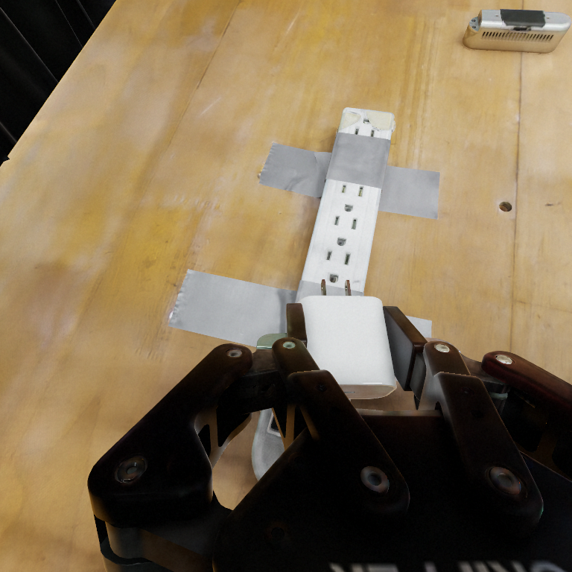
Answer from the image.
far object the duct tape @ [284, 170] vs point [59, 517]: The duct tape @ [284, 170]
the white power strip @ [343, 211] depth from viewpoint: 243 millimeters
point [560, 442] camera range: 96 millimeters
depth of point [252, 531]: 60 millimeters
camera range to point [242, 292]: 254 millimeters
